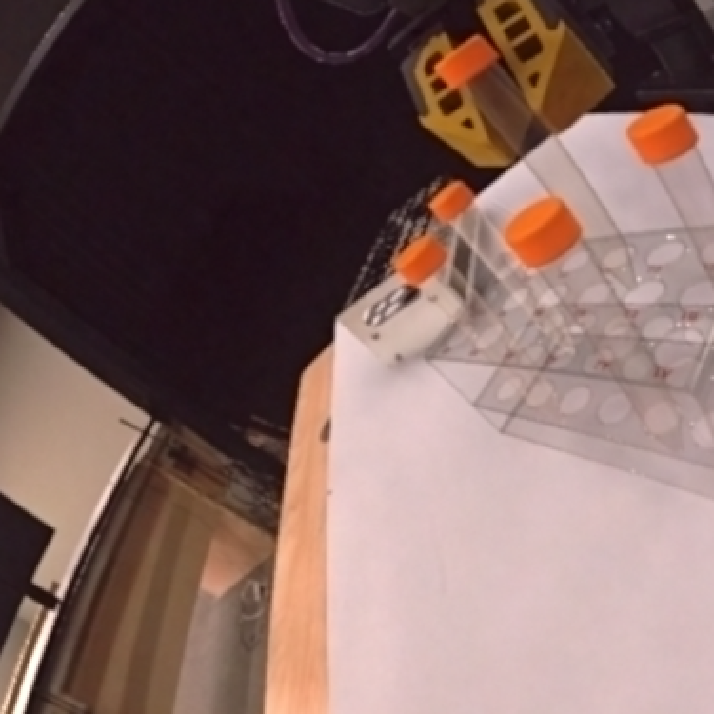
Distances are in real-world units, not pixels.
The estimated distance from the spot at (623, 52) to the spot at (303, 221) is 1168 mm.
The depth of the spot at (303, 221) is 1337 mm.
Of the pair the orange capped tube near (589, 212) and the spot at (277, 88), the one farther out is the spot at (277, 88).
The estimated depth of the spot at (99, 351) from the camera is 1331 mm.
